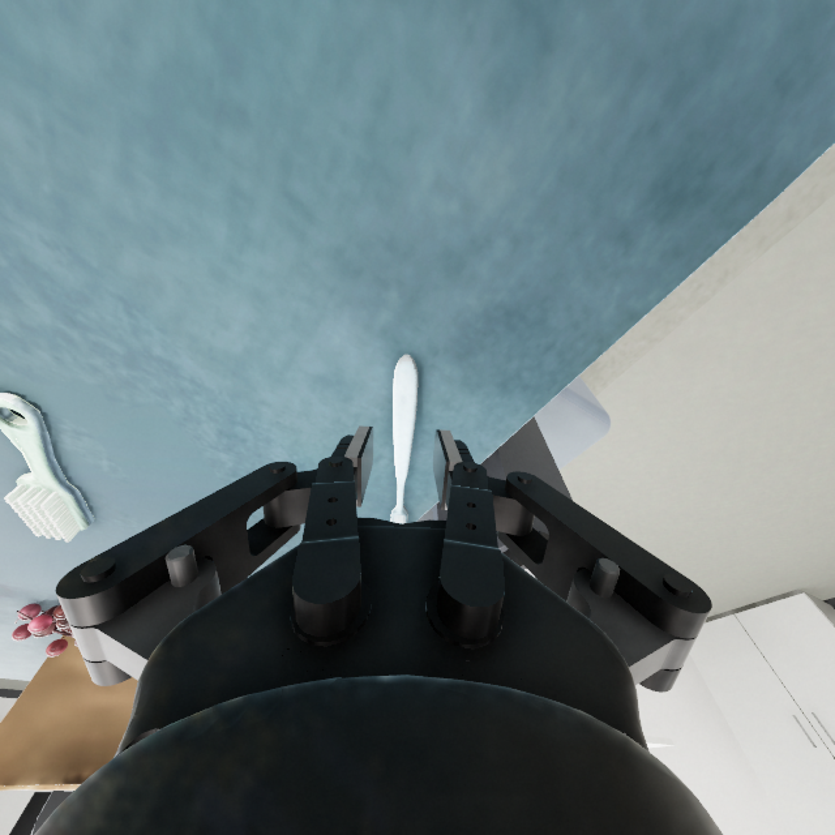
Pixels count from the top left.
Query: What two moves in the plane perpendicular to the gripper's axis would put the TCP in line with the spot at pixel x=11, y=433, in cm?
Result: 27.7 centimeters left, 1.8 centimeters down
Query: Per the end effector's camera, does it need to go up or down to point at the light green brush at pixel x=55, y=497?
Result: Down
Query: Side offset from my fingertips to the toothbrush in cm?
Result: 0.2 centimeters left
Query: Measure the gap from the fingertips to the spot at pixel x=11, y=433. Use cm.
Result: 28.7 centimeters
